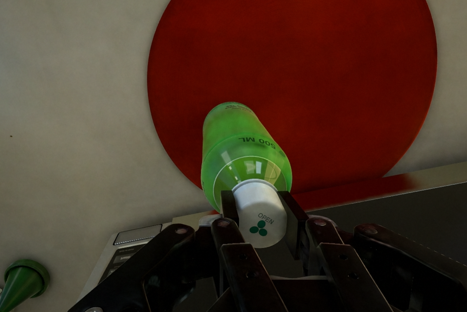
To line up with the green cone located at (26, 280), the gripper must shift left.
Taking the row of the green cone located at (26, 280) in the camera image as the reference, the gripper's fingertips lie above it.
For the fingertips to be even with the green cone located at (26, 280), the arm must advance 21.4 centimetres.
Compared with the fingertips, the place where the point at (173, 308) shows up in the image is lower.
